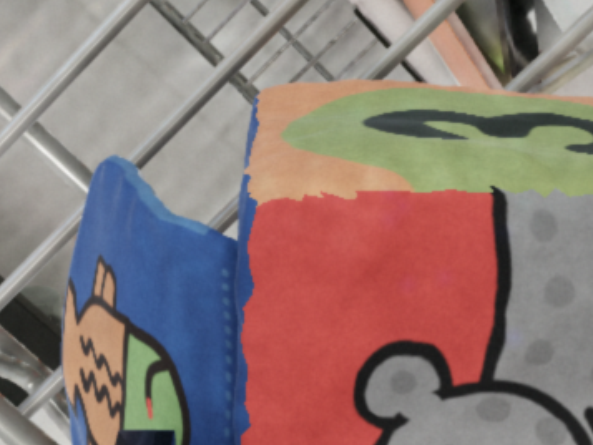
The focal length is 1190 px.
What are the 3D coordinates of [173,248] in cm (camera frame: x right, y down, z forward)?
(-1.6, 0.3, 15.8)

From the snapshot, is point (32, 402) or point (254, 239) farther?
point (32, 402)

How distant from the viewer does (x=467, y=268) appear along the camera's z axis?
14.2 centimetres

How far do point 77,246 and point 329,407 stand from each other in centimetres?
7.2

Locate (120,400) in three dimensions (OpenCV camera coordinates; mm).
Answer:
(-27, 27, 179)

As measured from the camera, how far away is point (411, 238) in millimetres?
141

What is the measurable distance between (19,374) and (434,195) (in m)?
0.137

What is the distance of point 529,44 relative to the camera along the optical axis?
1.855 ft

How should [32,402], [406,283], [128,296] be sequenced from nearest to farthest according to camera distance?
[406,283] < [128,296] < [32,402]

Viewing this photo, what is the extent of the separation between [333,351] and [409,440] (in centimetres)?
1.6

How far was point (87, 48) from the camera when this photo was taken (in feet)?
0.706

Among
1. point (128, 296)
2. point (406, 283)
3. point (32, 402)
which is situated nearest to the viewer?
point (406, 283)

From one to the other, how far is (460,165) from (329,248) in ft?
0.063

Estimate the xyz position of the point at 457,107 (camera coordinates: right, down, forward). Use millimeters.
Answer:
(26, -18, 190)

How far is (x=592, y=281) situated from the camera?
0.142 m

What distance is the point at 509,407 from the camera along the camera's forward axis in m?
0.147

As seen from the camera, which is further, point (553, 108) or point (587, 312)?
point (553, 108)

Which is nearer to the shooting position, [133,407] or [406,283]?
[406,283]

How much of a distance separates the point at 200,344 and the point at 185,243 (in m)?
0.014

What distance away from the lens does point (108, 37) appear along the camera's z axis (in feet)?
0.705

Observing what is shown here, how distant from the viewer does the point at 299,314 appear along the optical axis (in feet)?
0.472

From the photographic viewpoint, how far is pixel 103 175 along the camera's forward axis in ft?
0.634

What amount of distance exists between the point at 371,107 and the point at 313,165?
0.045 meters
